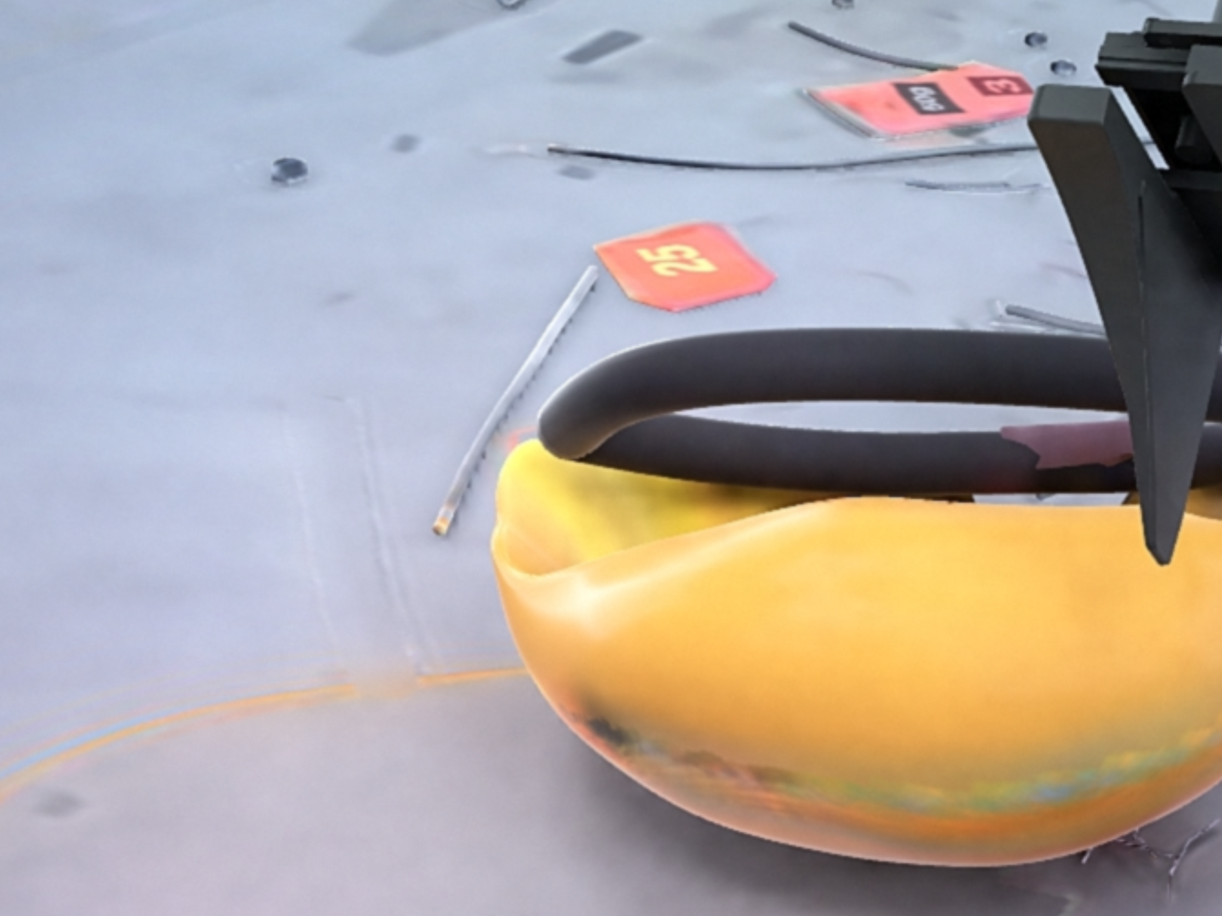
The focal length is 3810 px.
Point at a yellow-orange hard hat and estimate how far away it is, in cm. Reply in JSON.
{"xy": [773, 667], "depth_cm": 98.8}
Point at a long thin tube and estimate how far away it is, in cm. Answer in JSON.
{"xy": [459, 487], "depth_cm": 128.8}
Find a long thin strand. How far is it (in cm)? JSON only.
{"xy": [1024, 148], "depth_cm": 152.2}
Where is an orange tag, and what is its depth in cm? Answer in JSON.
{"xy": [702, 277], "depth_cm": 142.9}
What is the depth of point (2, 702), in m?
1.188
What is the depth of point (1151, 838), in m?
1.091
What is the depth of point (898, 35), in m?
1.639
